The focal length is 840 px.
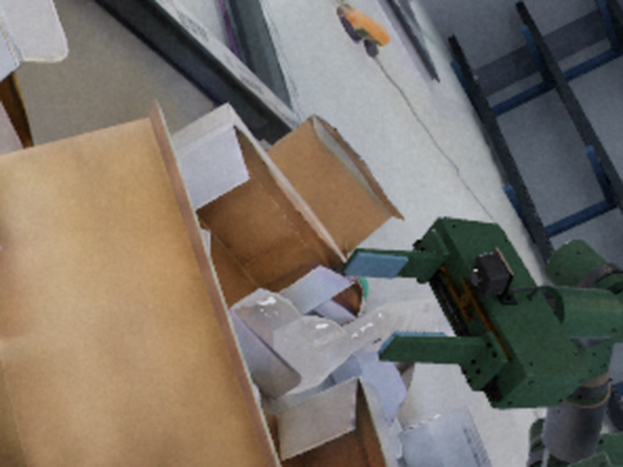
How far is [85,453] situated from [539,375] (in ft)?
1.138

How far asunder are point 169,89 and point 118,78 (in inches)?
4.14

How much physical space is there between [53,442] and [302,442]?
420 millimetres

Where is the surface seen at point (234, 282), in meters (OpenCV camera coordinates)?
(-0.073, 0.047, 0.822)

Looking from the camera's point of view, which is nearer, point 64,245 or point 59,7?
point 64,245

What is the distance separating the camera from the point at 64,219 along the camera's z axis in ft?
1.226

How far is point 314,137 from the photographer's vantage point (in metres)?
0.897

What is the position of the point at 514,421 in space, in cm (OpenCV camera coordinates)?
(46.4, 42.8, 189.7)

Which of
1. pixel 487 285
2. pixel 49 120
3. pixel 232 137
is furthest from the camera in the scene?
pixel 232 137

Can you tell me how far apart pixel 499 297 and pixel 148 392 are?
13.32 inches

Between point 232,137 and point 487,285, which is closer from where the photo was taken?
point 487,285

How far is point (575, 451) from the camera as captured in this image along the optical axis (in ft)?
2.847

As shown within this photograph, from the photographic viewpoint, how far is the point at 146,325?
36.2 centimetres

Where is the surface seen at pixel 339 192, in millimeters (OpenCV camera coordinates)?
(34, -48, 965)

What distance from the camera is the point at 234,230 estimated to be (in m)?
0.826

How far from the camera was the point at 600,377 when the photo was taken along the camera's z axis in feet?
2.699

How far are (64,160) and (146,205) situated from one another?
1.65 inches

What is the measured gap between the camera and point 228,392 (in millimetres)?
355

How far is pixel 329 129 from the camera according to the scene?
88.5cm

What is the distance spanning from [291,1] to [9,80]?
3.957 ft

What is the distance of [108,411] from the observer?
0.349 metres

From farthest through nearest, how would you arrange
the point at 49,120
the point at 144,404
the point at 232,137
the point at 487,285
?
the point at 232,137 > the point at 49,120 > the point at 487,285 > the point at 144,404

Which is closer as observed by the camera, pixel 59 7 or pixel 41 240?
pixel 41 240
